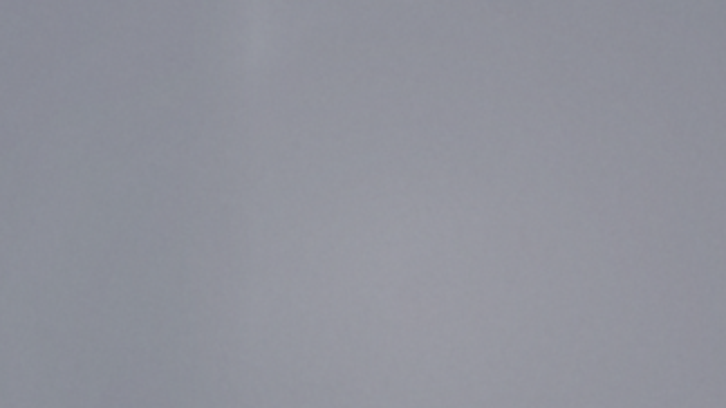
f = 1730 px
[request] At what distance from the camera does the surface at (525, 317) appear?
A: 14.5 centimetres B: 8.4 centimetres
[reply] B
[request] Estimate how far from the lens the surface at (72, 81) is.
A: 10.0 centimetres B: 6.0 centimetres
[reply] A
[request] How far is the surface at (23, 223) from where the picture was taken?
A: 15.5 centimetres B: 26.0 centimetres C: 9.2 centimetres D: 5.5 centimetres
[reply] C
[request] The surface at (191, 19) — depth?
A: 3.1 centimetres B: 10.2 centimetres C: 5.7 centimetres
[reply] B
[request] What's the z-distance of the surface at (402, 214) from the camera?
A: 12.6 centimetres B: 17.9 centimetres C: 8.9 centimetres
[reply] C
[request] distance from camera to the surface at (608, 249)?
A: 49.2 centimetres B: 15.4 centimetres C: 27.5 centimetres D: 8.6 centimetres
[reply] D
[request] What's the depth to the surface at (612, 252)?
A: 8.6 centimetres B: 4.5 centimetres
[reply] A
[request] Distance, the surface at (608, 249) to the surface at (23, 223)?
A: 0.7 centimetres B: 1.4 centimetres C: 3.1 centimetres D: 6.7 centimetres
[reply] C
